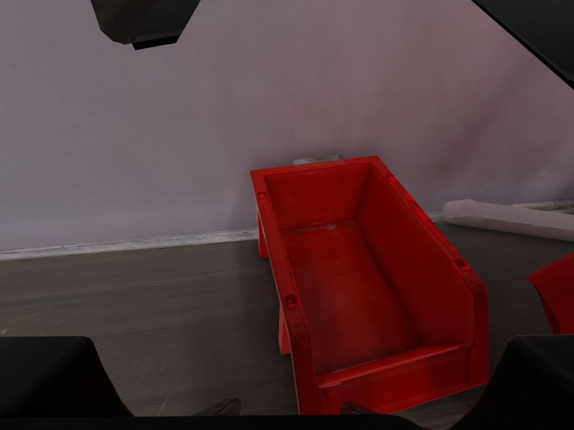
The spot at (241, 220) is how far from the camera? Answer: 30.8cm.
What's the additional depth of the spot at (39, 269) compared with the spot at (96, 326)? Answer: 3.3cm.
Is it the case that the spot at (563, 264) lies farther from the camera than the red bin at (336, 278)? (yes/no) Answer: No.
